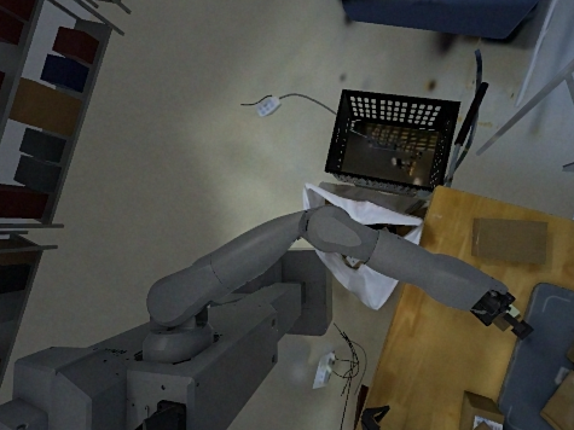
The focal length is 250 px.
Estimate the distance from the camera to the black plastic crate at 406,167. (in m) 1.200 meters.
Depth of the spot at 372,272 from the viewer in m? 1.087 meters.
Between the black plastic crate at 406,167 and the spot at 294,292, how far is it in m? 0.854 meters.
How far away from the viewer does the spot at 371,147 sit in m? 1.269 meters.
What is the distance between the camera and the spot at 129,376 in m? 0.590 meters.
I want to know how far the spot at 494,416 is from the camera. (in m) 0.671 meters.
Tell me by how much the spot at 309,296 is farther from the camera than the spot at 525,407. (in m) 0.804 meters.
